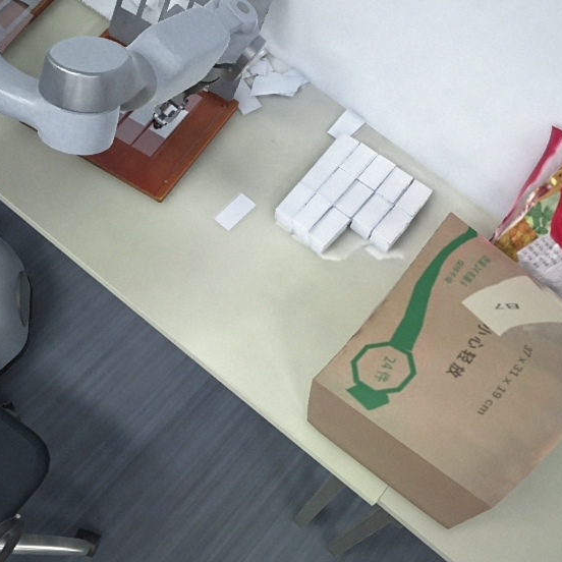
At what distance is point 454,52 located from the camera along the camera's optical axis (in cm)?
127.2

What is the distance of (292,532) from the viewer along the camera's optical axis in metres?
1.895

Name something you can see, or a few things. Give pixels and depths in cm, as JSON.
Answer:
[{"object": "red printed plastic bag", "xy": [555, 214], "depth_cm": 128.3}, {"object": "cardboard box", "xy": [418, 380], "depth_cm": 108.2}]

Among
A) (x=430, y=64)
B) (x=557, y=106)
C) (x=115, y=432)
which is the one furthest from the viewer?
(x=115, y=432)

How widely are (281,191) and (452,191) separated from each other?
34.1 cm

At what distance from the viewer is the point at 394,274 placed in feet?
4.594

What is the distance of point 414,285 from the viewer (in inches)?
45.97

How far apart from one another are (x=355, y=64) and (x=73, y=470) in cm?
116.9

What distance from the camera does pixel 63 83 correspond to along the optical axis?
0.852 m

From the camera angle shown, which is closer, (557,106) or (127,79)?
(127,79)

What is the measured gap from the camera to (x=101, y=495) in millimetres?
1879

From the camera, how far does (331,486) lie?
4.899ft

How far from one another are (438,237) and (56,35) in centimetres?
86.7

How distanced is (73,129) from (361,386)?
1.687ft

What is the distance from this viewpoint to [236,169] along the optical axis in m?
1.455

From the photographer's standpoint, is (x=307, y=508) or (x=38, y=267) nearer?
(x=307, y=508)

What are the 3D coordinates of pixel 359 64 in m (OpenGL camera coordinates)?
(0.149, 0.407, -1.440)

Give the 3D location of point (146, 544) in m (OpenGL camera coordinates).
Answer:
(-0.318, -0.622, -1.843)
